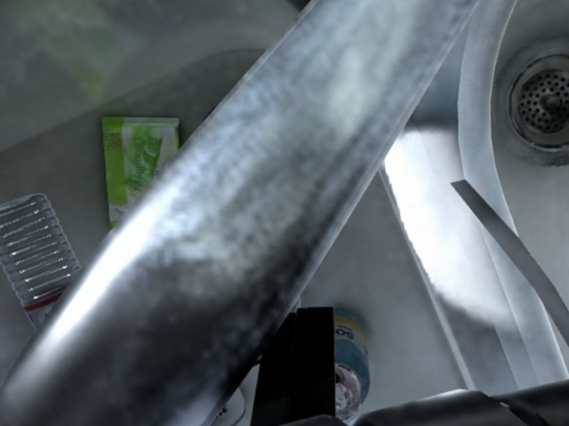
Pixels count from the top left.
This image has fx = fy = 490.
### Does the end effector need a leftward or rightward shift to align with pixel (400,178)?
right

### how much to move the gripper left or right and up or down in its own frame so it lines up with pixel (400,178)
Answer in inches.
right: 1.6, then down: 1.2

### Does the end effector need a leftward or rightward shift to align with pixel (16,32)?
left

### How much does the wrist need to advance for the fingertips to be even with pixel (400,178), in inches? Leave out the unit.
6.3

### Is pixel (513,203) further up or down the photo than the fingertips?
up

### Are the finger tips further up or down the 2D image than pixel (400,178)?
down

